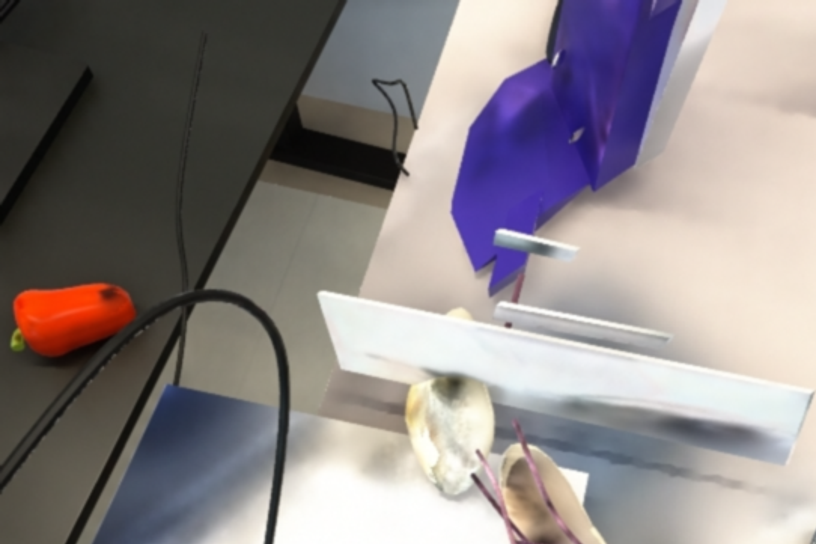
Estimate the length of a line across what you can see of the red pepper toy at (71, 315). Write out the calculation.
Physical size: about 4.1 cm
Opposite edges: (69, 288), (75, 348)
Size in the image = sqrt((75 - 69)^2 + (348 - 288)^2) = 60 px
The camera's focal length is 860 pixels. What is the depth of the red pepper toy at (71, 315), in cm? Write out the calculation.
Depth = focal length * physical size / size in the image = 860 * 4.1 / 60 = 58.8 cm
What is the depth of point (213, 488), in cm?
43.0
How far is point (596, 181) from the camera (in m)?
0.52
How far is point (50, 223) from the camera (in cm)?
66.1
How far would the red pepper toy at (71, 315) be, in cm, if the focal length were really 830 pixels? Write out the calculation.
Depth = focal length * physical size / size in the image = 830 * 4.1 / 60 = 56.7 cm
